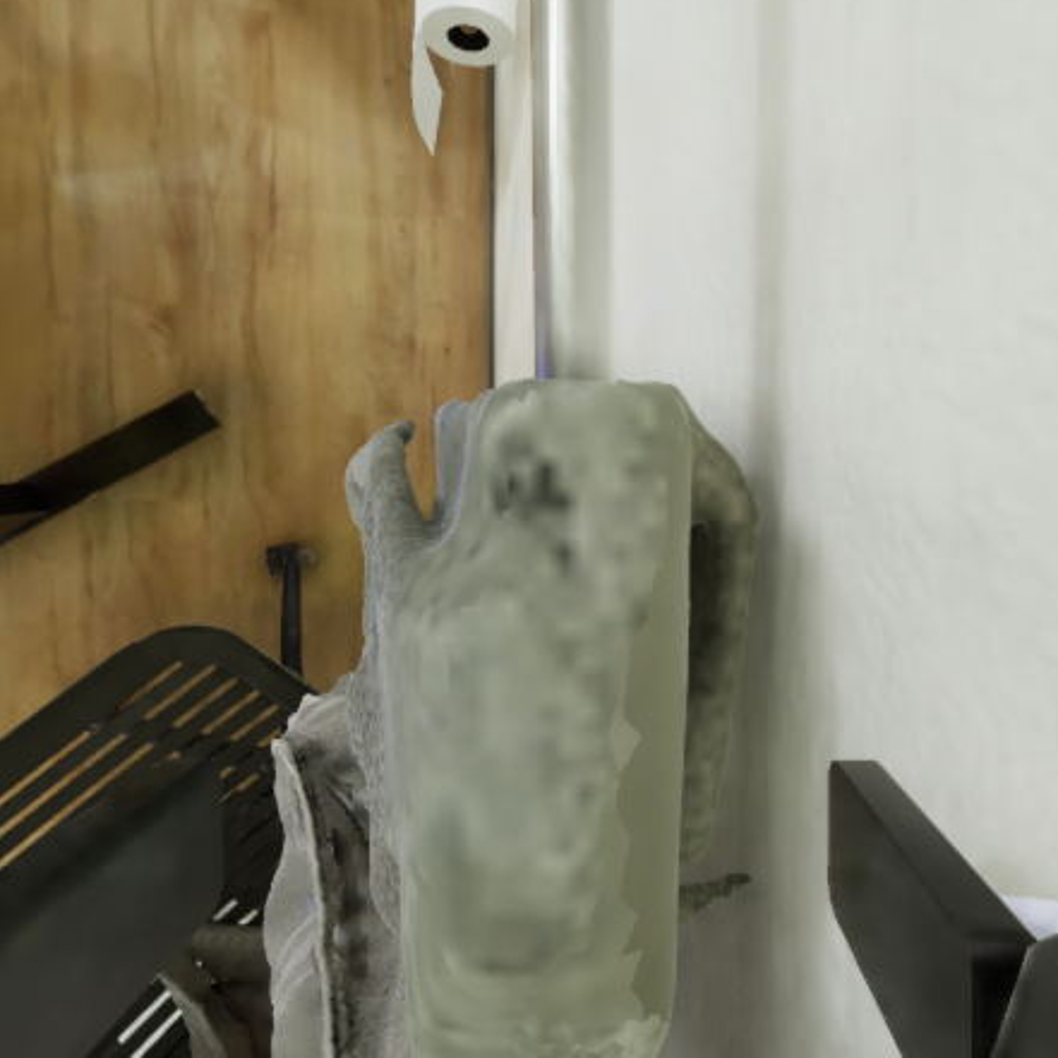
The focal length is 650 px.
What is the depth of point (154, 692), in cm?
68.7
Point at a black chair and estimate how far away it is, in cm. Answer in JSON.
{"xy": [133, 670], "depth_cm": 67.7}
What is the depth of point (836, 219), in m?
0.167
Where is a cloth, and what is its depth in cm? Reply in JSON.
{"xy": [495, 881], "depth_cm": 11.8}
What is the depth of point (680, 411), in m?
0.135
